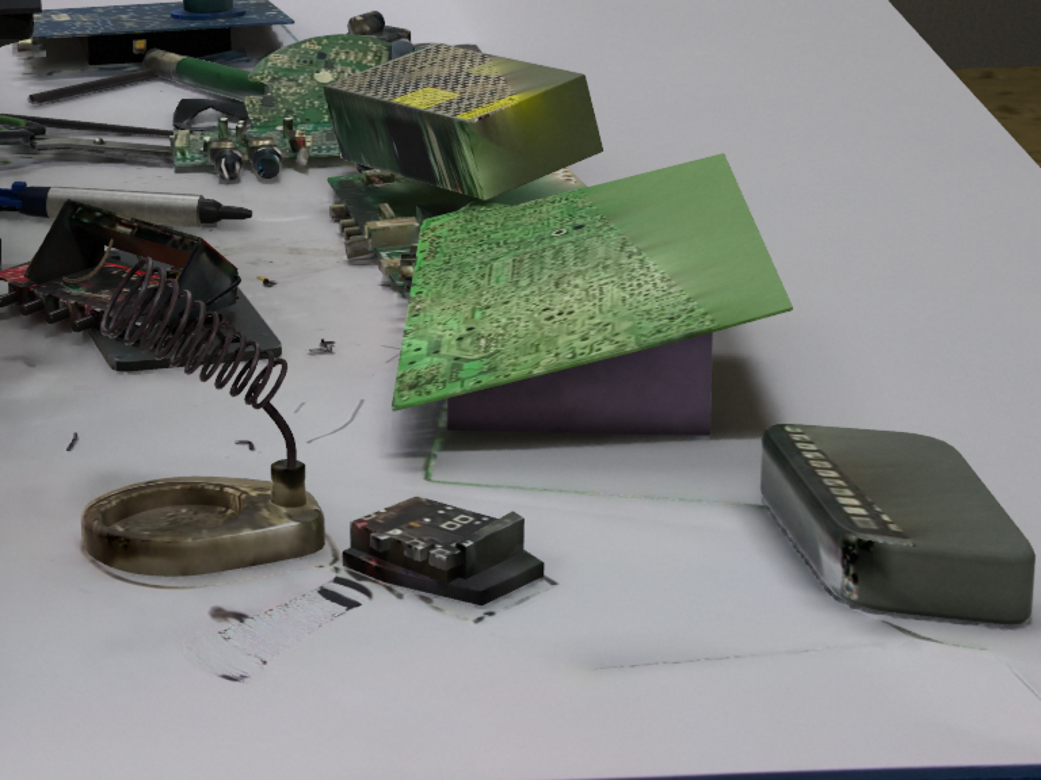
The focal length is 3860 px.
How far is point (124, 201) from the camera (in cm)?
205.7
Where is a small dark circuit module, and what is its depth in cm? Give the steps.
Position in the image: (410, 546)
Edges: (349, 535), (544, 565)
Size in the image = √((544 - 349)² + (565 - 535)²) = 197 px
Actual size ≈ 8.3 cm
Depth = focal length × actual size / size in the image = 3860 × 8.3 / 197 = 162.6 cm
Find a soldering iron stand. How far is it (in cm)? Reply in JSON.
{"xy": [163, 528], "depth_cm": 164.5}
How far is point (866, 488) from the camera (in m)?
1.619
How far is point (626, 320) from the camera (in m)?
1.737
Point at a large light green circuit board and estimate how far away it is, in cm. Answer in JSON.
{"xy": [586, 317], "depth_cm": 175.4}
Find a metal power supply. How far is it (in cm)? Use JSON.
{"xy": [492, 146], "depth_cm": 192.1}
